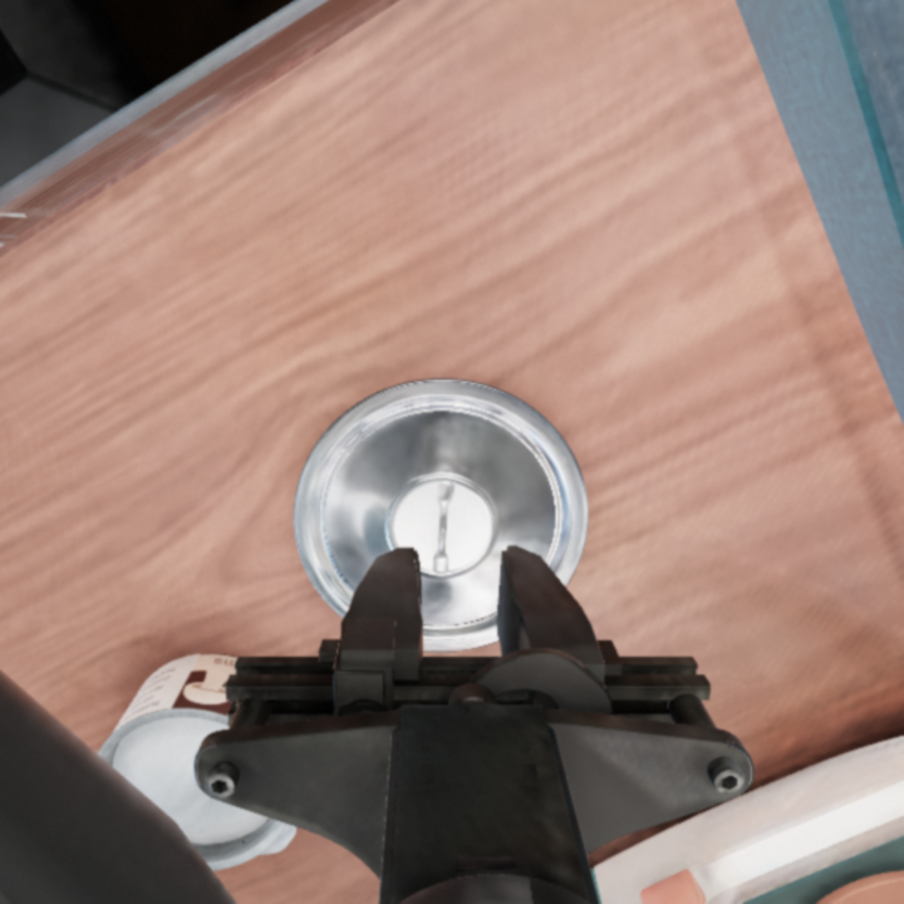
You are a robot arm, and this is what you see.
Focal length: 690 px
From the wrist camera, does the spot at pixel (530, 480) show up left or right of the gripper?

Should be right.

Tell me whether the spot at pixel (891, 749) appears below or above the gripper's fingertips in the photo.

In the photo, the spot at pixel (891, 749) is below the gripper's fingertips.

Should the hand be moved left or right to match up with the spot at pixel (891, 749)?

Going by the photo, right.

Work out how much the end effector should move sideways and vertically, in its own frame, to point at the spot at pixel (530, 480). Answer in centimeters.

You'd move 2.6 centimeters to the right and 1.5 centimeters up.

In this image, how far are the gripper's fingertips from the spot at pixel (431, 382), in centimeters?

About 6.8 centimeters.

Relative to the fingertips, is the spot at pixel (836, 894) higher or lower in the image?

The spot at pixel (836, 894) is lower in the image.

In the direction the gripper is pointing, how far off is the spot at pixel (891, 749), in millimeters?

37 millimeters from the fingertips.

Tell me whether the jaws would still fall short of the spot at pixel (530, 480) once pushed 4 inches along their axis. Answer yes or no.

No

